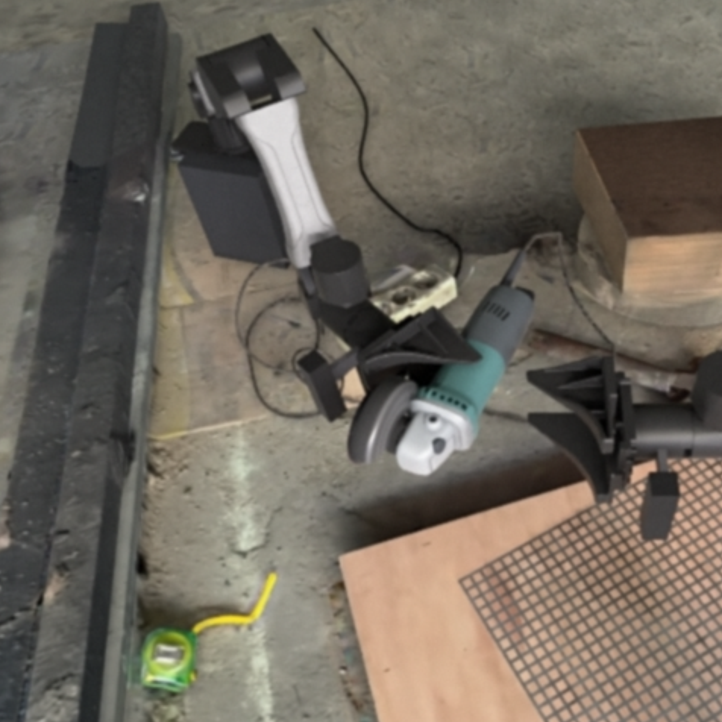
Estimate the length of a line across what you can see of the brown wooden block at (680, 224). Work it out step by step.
Physical span ≈ 31.9 cm
Edge pixels: (671, 119), (689, 325)
Span in the image = √((689 − 671)² + (325 − 119)²) = 207 px
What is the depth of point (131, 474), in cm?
107.7
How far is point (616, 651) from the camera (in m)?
0.867
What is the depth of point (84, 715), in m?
0.849
